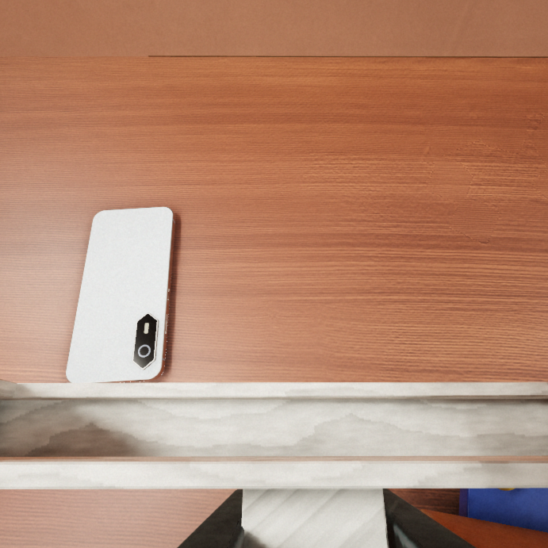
Q1. What's the distance to the phone at (141, 245) from the camera position?
A1. 30.7 cm.

Q2. How far is the phone at (141, 245) to the point at (117, 341)?
A2. 8.1 cm.

Q3. depth from camera for the point at (147, 504)
A3. 24.3 cm.

